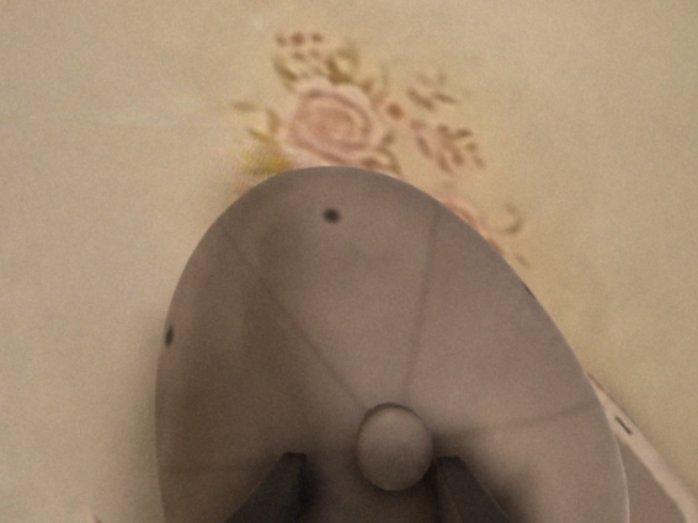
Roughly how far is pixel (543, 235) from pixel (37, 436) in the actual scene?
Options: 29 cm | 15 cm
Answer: 29 cm
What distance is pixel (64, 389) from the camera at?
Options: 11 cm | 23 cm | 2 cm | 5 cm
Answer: 23 cm
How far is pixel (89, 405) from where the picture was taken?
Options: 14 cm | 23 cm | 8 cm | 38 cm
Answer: 23 cm
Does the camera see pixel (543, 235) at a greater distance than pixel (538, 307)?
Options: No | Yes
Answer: Yes
